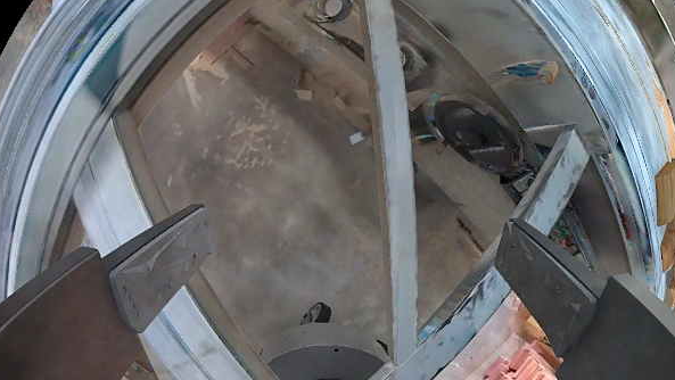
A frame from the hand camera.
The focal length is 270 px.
Determine the lateral and vertical displacement of the end effector required to align it with the machine table at pixel (576,50) in the gripper frame.
right: 0.275 meters and up: 0.158 meters

Say which of the spot at pixel (212,29) and the spot at pixel (405,331) is closer to the gripper's fingertips.
the spot at pixel (405,331)

How much reach is still needed along the approach axis to get level with the machine table at pixel (576,50)?
~0.224 meters

